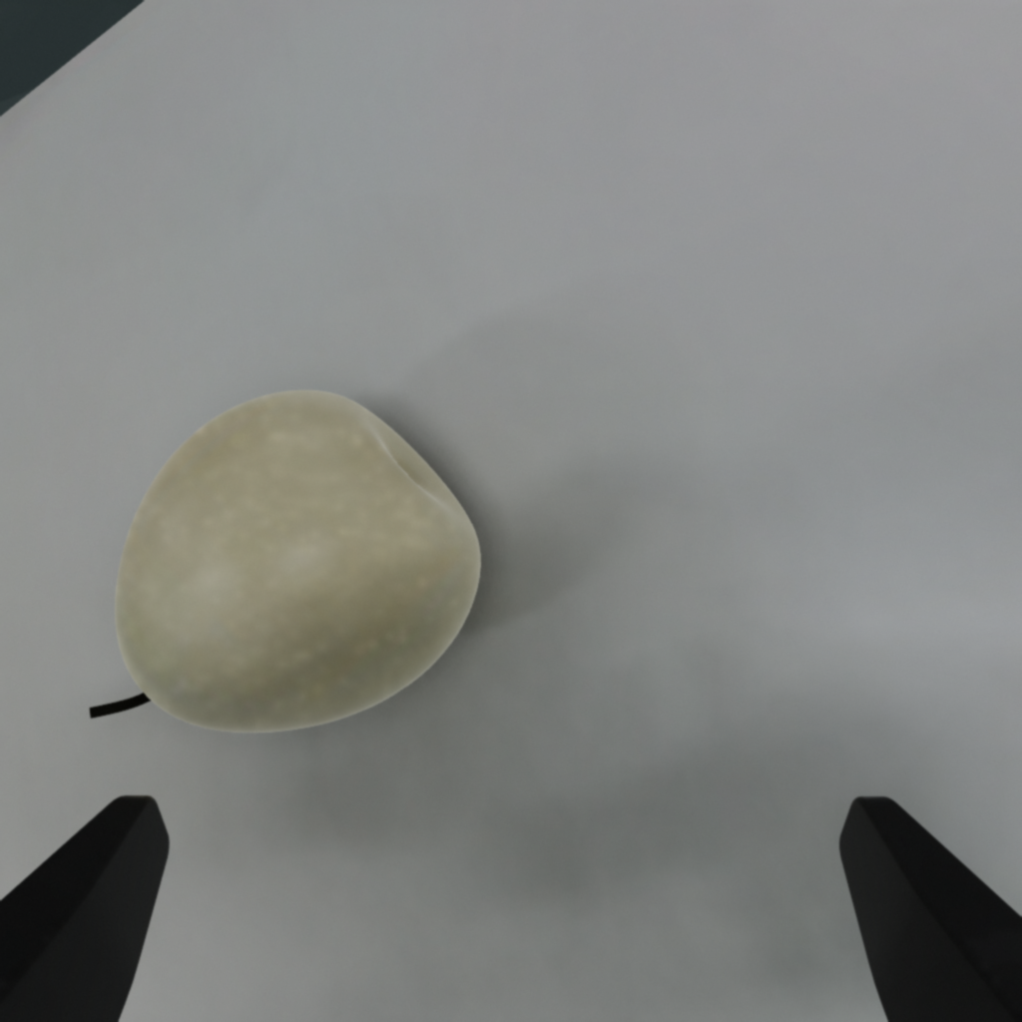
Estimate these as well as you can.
Prompt: The pale yellow pear @ (269, 549): how wide (inches)? Round it.
Response: 3 inches

Prompt: How far into the scene is the pale yellow pear @ (269, 549), counting from the camera?
Options: 3 inches | 5 inches
Response: 5 inches

